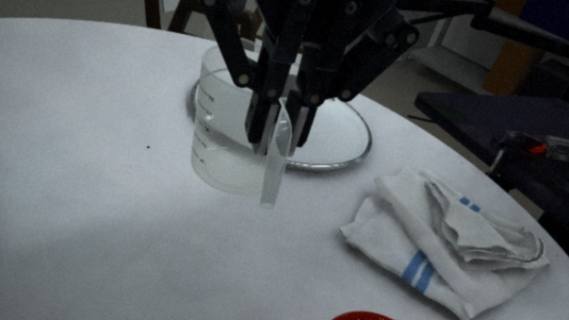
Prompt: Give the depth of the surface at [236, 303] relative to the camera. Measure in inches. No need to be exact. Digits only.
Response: 17

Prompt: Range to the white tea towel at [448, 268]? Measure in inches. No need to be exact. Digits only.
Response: 20

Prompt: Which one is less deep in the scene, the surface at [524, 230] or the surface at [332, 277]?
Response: surface at [332, 277]

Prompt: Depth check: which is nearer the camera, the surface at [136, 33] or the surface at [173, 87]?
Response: surface at [173, 87]

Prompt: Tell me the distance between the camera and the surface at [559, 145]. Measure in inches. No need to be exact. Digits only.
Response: 31

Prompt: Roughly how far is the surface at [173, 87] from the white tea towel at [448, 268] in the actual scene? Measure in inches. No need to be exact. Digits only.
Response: 16

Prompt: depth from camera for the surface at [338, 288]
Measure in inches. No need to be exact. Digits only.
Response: 19

